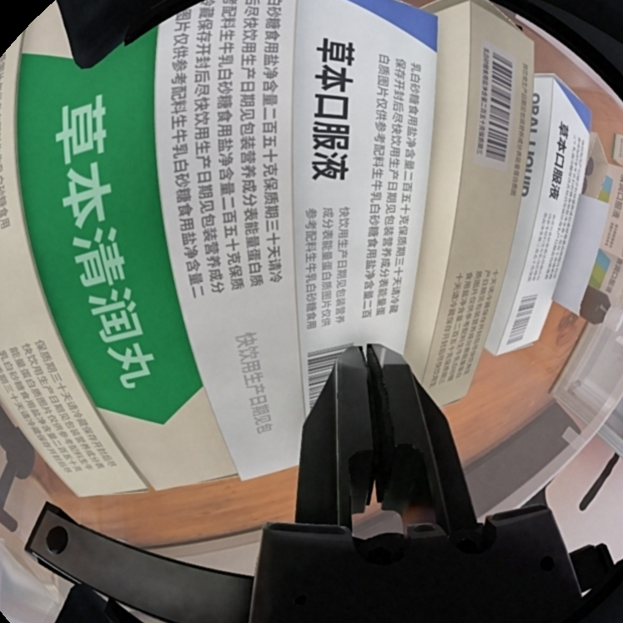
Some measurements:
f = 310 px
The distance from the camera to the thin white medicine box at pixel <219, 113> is 4.5 centimetres.
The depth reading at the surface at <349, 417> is 6.0 centimetres.
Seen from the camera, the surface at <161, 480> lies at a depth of 8.4 centimetres.
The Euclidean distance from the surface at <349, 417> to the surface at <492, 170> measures 7.9 centimetres.
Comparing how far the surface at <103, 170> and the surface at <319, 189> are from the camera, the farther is the surface at <319, 189>.
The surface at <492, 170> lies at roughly 7.2 centimetres from the camera.
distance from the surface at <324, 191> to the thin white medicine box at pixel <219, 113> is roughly 3.7 centimetres
